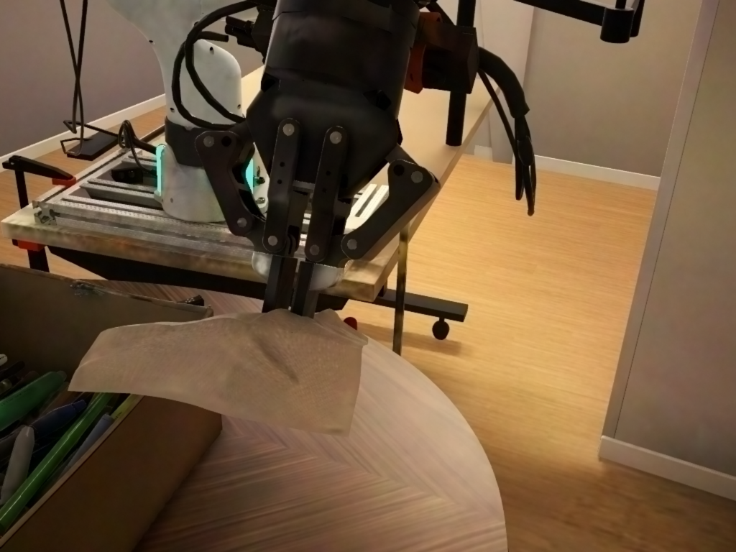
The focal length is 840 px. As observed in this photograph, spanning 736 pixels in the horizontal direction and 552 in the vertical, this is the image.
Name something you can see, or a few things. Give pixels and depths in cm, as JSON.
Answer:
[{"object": "green writing utensil", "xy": [37, 479], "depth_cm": 49.3}, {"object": "blue pen", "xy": [42, 425], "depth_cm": 53.1}, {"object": "green highlighter", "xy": [14, 410], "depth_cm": 56.3}, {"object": "crumpled paper", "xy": [196, 363], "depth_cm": 38.4}]

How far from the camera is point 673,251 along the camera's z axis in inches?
70.66

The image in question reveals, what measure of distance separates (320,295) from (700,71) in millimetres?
917

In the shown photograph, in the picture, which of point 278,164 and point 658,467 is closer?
point 278,164

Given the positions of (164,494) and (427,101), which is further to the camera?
(427,101)

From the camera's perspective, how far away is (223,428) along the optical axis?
0.624 metres

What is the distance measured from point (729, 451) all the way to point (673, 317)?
1.150ft

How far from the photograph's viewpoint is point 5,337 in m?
0.638

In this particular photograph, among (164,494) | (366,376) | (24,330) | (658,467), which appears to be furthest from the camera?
(658,467)

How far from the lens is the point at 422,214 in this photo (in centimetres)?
145.3

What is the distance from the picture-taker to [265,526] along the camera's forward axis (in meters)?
0.543

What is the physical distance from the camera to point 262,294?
1280mm

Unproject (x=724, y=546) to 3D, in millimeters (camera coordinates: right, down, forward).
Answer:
(773, 586, 1818)

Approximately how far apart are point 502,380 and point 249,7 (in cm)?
197.4

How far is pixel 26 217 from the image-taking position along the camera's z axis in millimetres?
1340

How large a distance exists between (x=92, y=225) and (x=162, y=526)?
844 mm

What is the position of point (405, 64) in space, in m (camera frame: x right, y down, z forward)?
(0.019, -0.108, 0.430)

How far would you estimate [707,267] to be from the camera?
69.94 inches
